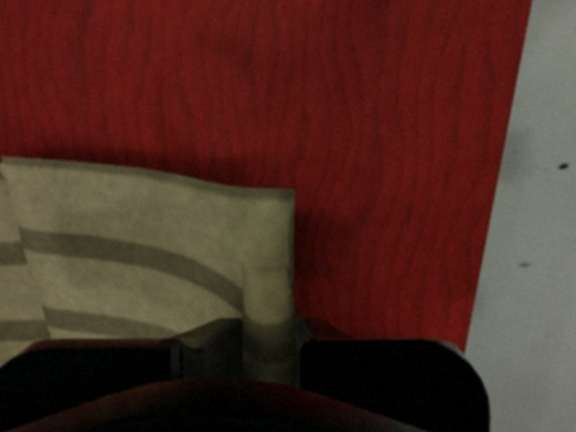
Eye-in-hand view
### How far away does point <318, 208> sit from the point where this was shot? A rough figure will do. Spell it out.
Sixteen centimetres

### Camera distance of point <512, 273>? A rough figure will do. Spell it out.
Twenty-eight centimetres

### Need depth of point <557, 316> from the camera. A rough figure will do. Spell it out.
Twenty-eight centimetres

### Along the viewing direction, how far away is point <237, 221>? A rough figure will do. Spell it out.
Thirteen centimetres

